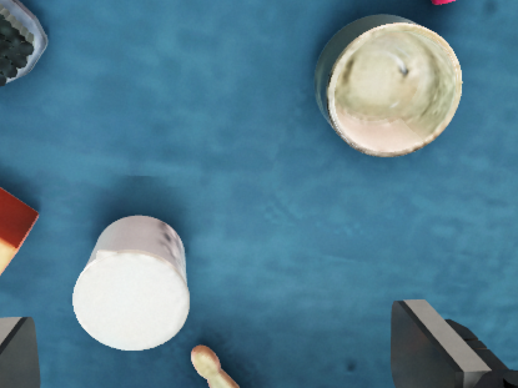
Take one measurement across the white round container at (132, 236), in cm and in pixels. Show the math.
Physical size ≈ 4.4 cm
Edges: (98, 239), (184, 252)
Apparent size = √((184 - 98)² + (252 - 239)²) = 87 px
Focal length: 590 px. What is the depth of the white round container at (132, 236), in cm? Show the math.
Distance = focal length × physical size / apparent size = 590 × 4.4 / 87 = 29.8 cm
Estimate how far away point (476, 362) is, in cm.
10.8
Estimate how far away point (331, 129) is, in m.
0.301
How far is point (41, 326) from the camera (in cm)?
34.0
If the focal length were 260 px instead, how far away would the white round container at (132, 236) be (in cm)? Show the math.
Distance = focal length × physical size / apparent size = 260 × 4.4 / 87 = 13.1 cm
